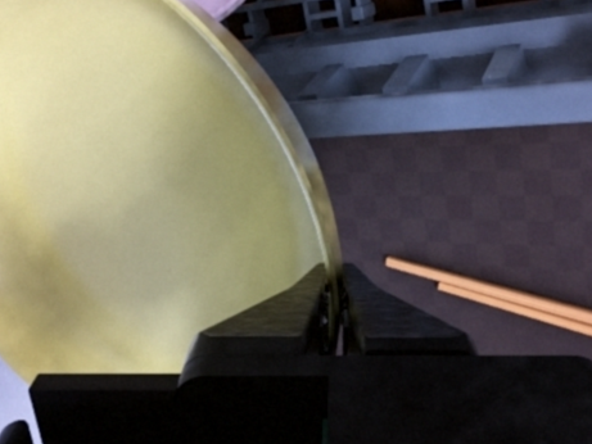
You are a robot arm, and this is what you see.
* **sensor-to-spot at pixel x=62, y=84 distance:** 231 mm.
* **the spot at pixel x=582, y=275 range from camera:** 324 mm.
* **the spot at pixel x=235, y=137 or the spot at pixel x=584, y=429 farther away:** The spot at pixel x=235, y=137.
* **the spot at pixel x=541, y=338 depth (from camera):** 349 mm.
